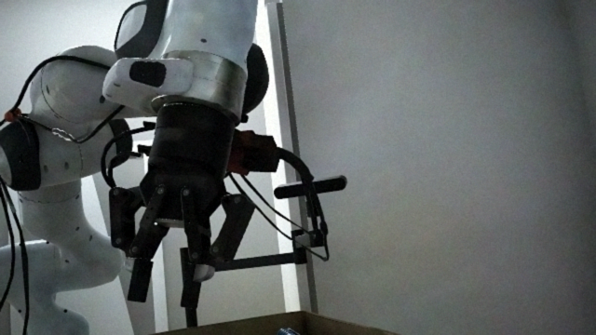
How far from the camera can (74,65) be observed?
749 mm

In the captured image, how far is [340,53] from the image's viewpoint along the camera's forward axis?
6.806ft

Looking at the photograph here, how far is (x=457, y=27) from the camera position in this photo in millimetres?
2128

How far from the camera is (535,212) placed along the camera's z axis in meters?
2.02

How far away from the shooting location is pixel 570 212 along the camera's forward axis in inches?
79.94

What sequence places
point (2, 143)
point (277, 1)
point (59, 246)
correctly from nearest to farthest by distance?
point (2, 143) < point (59, 246) < point (277, 1)

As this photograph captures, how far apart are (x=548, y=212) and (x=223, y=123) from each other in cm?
181.2

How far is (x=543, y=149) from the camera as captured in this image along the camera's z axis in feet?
6.78

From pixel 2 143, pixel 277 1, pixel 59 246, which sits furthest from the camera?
pixel 277 1

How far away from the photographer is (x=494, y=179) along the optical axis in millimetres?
2032

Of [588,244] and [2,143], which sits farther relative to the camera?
[588,244]

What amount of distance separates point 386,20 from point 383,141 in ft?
1.55

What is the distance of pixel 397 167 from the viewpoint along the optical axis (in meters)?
2.01

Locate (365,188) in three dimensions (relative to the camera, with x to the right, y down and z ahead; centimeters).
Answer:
(24.2, 7.5, 199.0)

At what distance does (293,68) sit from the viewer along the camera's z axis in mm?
2051

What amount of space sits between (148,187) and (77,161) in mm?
428

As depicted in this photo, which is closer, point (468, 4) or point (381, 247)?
point (381, 247)

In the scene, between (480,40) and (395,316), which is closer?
(395,316)

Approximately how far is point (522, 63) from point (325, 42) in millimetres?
760

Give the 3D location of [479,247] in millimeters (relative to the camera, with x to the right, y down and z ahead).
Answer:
(646, 287, 1982)

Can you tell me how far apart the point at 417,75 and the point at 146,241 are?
1734mm

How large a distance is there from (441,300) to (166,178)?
161.9cm

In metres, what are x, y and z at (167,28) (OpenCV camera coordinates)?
(-0.129, -0.137, 0.547)
